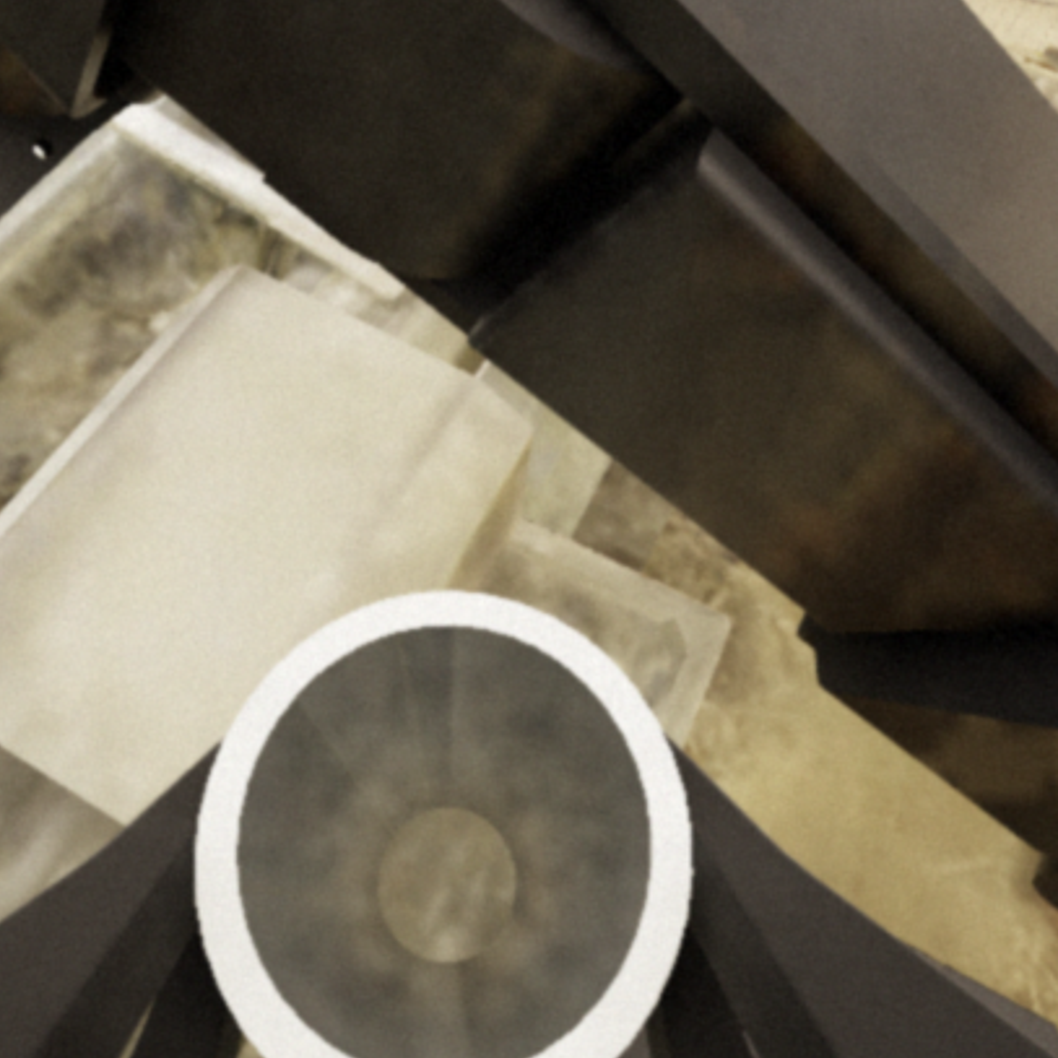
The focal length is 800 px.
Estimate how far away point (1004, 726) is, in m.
0.14
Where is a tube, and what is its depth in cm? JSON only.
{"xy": [513, 726], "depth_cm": 11.5}
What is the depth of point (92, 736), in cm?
17.4
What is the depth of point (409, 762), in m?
0.15
